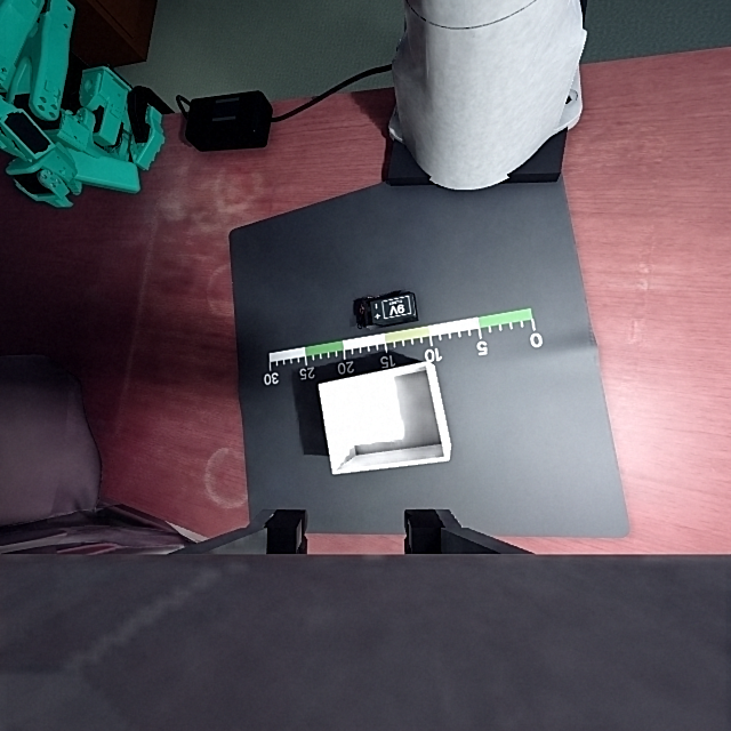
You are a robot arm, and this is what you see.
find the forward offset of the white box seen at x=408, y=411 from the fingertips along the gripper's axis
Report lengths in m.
about 0.228m

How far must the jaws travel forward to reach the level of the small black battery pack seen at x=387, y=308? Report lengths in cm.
about 21.4cm

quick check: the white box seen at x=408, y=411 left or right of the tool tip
right

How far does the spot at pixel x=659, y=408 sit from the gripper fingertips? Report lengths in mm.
about 314mm

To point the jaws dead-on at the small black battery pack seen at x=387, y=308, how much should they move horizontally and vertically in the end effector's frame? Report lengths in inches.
right: 1.1in / up: 5.3in

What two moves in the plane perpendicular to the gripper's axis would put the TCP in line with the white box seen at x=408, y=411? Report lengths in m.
right: 0.049m / up: 0.027m

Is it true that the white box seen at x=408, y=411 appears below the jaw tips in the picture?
no

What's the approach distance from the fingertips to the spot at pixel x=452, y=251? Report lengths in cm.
about 21.2cm

